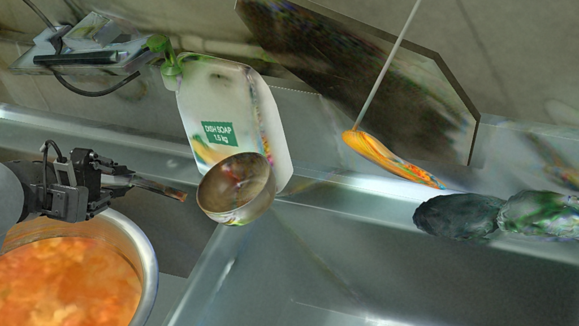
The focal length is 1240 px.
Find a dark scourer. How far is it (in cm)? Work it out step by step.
Position in the image: (433, 219)
Edges: (455, 241), (461, 193)
Apparent span = √((461 − 455)² + (241 − 193)²) = 48 px
True span ≈ 7.3 cm
Depth = focal length × true span / apparent span = 1240 × 7.3 / 48 = 188.6 cm
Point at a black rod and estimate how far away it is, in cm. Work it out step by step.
Position in the image: (108, 56)
Edges: (32, 59), (118, 55)
Apparent span = √((118 − 32)² + (59 − 55)²) = 86 px
True span ≈ 13.5 cm
Depth = focal length × true span / apparent span = 1240 × 13.5 / 86 = 194.7 cm
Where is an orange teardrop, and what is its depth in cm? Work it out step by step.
Position in the image: (393, 162)
Edges: (343, 131), (430, 187)
Apparent span = √((430 − 343)² + (187 − 131)²) = 103 px
True span ≈ 13.6 cm
Depth = focal length × true span / apparent span = 1240 × 13.6 / 103 = 163.7 cm
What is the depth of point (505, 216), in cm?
174.9
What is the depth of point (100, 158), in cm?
159.5
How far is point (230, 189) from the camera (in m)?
1.68
